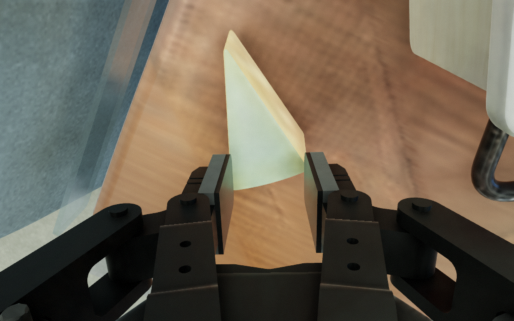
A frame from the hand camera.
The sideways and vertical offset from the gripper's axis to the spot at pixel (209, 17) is 27 millimetres left and 57 millimetres up.
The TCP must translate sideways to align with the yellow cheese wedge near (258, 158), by 4 millimetres left.
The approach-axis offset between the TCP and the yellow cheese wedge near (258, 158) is 14 millimetres.
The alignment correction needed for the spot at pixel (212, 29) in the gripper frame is 26 millimetres left and 52 millimetres up.
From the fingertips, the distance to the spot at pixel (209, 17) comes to 82 millimetres.
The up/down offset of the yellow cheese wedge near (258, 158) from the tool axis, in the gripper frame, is 4 millimetres up.
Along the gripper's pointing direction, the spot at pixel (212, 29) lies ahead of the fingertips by 52 millimetres.
